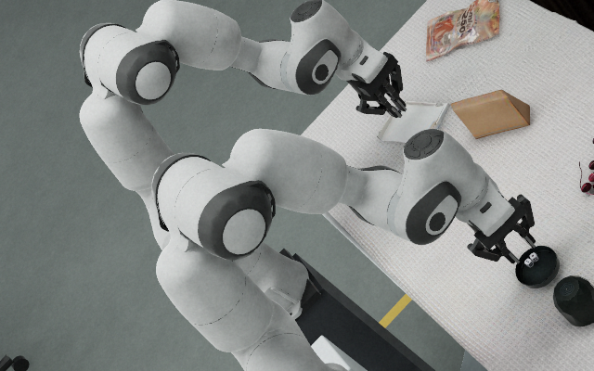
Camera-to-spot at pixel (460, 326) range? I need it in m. Looks like 2.18 m.
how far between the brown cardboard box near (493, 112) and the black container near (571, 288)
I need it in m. I get 0.47 m.
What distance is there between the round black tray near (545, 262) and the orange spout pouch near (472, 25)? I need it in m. Around 0.67 m.
